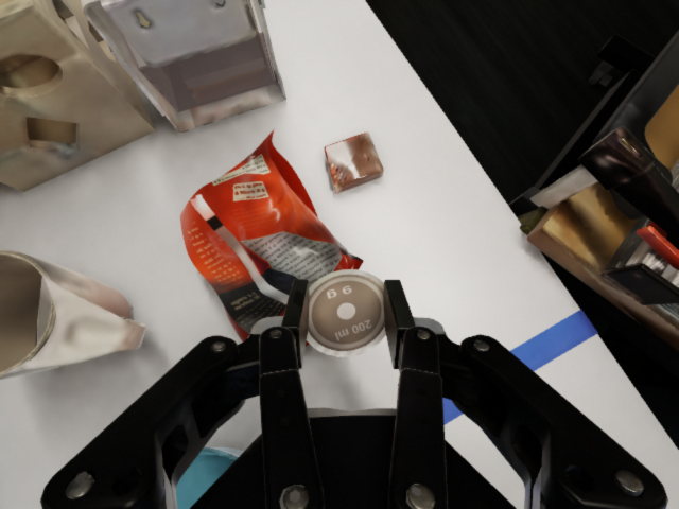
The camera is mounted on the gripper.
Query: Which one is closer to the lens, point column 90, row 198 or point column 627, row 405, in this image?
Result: point column 627, row 405
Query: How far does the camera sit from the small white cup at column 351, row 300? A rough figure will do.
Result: approximately 17 centimeters
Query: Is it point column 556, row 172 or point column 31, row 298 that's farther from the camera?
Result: point column 556, row 172
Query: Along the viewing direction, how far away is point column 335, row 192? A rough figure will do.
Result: approximately 33 centimeters
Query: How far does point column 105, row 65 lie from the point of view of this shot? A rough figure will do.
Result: approximately 29 centimeters
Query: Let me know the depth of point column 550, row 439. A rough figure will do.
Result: approximately 9 centimeters
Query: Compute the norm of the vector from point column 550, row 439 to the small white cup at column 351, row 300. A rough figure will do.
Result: approximately 10 centimeters
